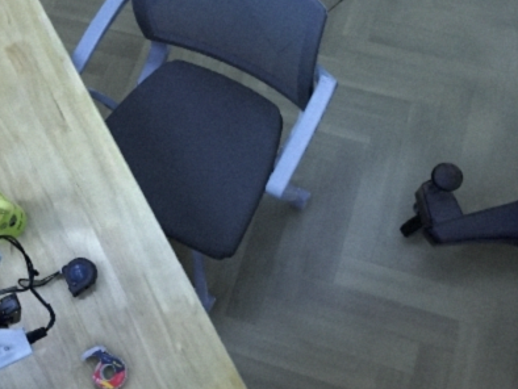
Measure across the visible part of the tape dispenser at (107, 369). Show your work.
True size ≈ 8.8 cm
Endpoints: (96, 345), (117, 388)
Apparent size = √((117 − 96)² + (388 − 345)²) = 48 px
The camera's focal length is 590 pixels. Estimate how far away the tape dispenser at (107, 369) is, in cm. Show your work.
Depth = focal length × true size / apparent size = 590 × 8.8 / 48 = 108.2 cm
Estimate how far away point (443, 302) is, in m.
1.75
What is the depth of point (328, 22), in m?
2.08
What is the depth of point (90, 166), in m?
1.23
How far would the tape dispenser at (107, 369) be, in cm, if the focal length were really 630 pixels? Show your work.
Depth = focal length × true size / apparent size = 630 × 8.8 / 48 = 115.5 cm
